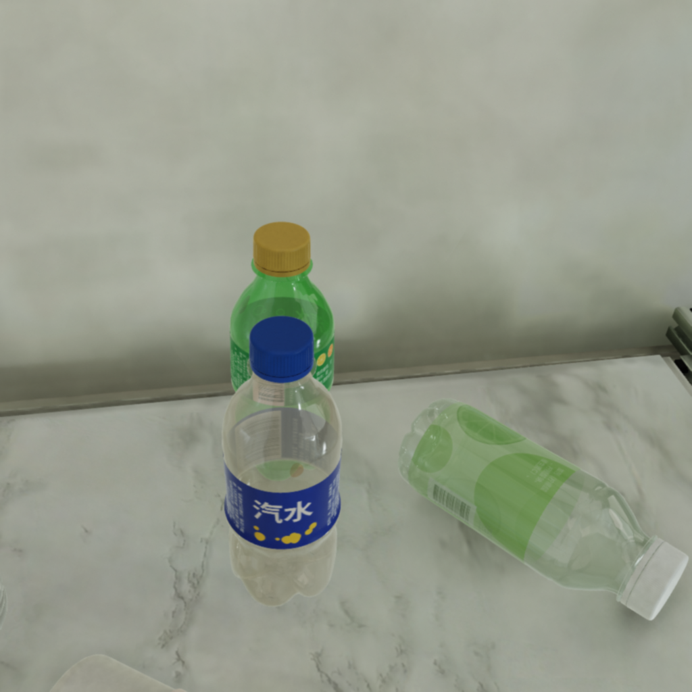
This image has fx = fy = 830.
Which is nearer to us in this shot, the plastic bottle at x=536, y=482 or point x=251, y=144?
the plastic bottle at x=536, y=482
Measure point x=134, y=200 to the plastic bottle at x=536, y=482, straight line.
approximately 30.7 cm
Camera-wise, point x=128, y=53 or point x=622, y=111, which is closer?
point x=128, y=53
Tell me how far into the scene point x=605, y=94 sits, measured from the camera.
approximately 55.2 cm
